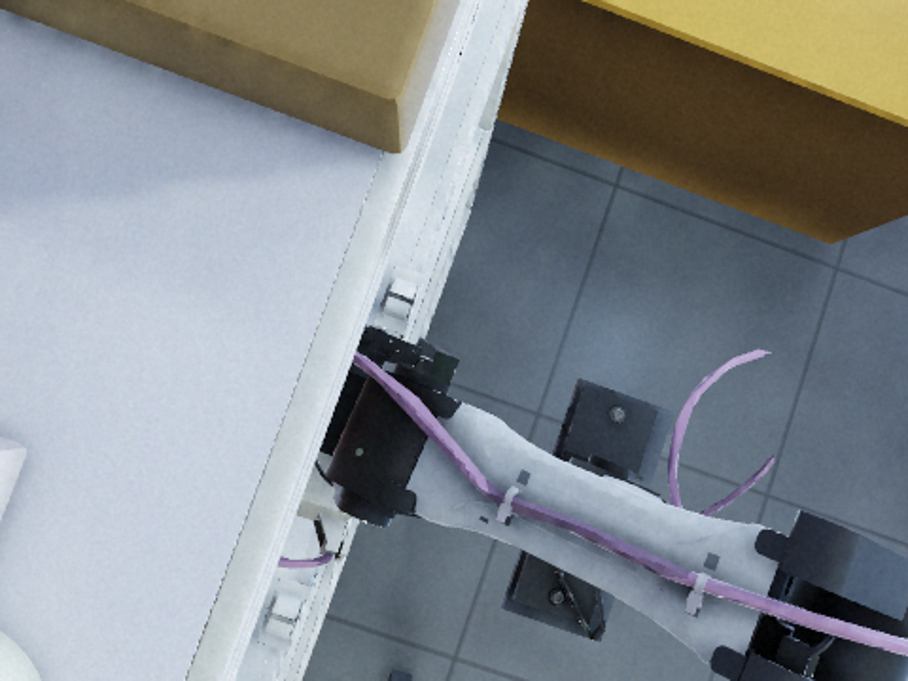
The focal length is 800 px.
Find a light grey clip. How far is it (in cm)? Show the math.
Pixel: (279, 636)
Endpoints: (273, 646), (297, 583)
Size in the image = √((297 - 273)² + (646 - 583)²) = 67 px
True size ≈ 6.0 cm
Depth = focal length · true size / size in the image = 800 · 6.0 / 67 = 71.6 cm
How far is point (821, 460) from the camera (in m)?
2.119
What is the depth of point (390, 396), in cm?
43.1
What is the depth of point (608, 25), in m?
1.478
